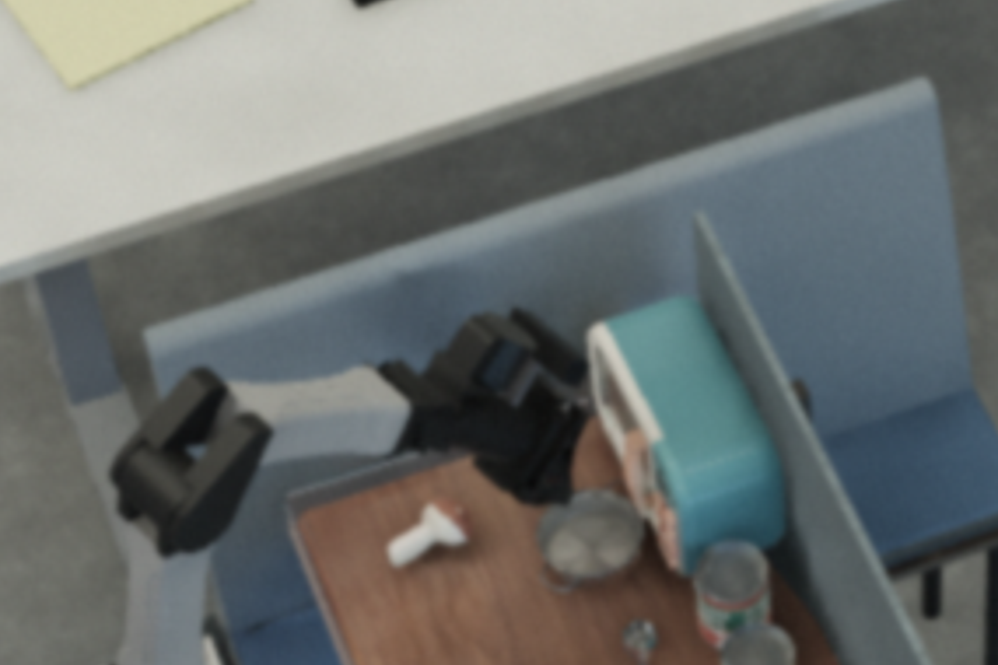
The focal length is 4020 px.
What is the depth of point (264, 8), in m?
4.08
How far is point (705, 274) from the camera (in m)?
3.67
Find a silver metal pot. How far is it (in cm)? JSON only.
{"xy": [586, 526], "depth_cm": 372.7}
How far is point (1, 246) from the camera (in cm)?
390.1
